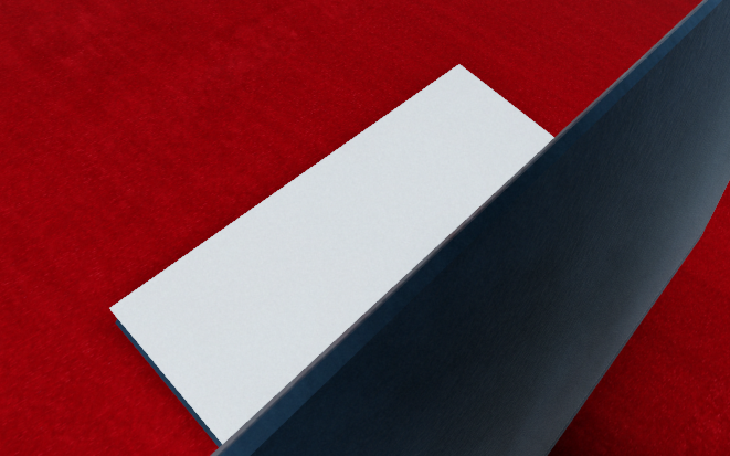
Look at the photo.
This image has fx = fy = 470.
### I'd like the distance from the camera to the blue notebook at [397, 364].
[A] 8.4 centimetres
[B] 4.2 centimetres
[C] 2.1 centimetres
[B] 4.2 centimetres

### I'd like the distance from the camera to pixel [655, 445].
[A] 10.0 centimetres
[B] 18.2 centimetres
[B] 18.2 centimetres

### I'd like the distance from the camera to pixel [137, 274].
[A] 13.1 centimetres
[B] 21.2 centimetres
[B] 21.2 centimetres

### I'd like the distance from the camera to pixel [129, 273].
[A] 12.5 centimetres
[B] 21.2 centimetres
[B] 21.2 centimetres

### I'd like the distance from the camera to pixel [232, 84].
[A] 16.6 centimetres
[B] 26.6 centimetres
[B] 26.6 centimetres

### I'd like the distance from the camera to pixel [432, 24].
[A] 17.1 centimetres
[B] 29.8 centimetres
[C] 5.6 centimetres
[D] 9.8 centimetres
[B] 29.8 centimetres

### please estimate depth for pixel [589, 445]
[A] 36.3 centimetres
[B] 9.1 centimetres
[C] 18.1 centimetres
[C] 18.1 centimetres

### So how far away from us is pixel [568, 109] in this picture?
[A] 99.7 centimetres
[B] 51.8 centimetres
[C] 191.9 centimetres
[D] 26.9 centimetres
[D] 26.9 centimetres

